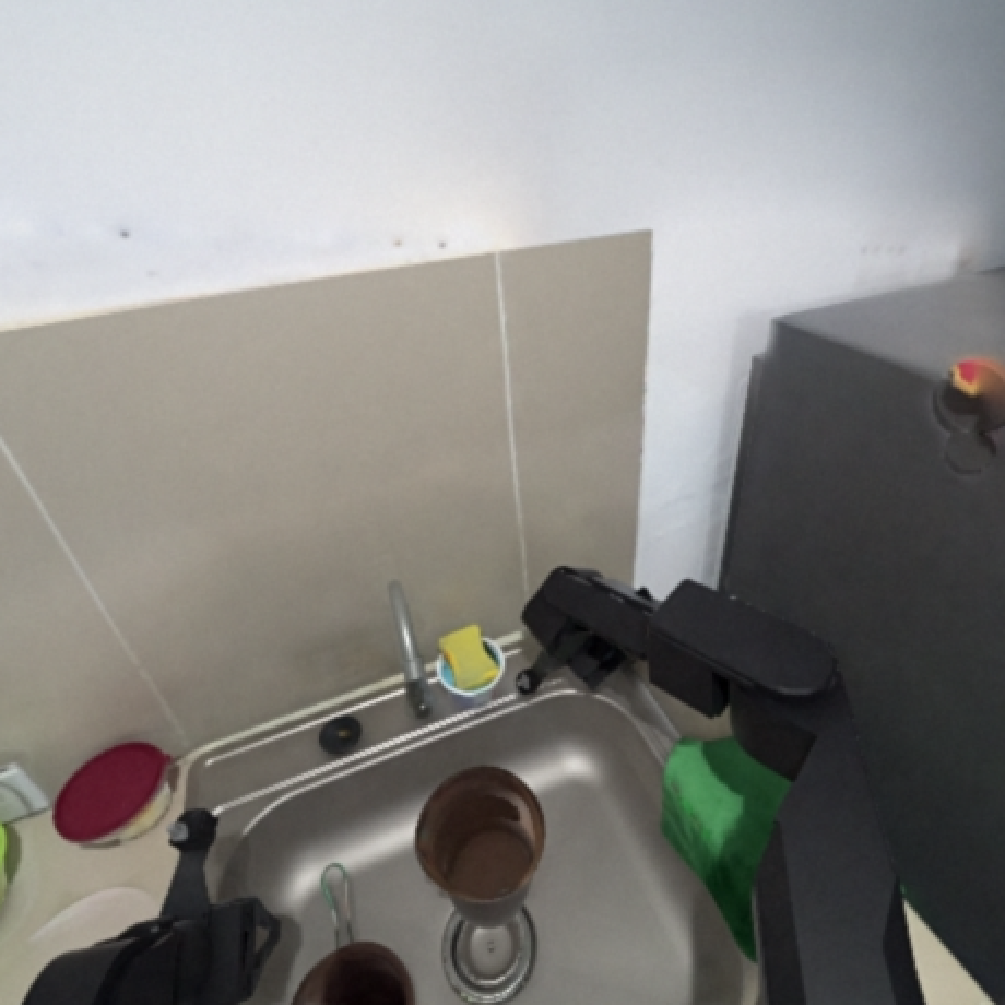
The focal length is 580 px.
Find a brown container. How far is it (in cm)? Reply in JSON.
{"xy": [459, 846], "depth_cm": 80.3}
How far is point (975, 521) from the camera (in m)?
0.57
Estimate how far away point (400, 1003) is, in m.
0.65
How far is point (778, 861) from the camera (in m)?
0.41
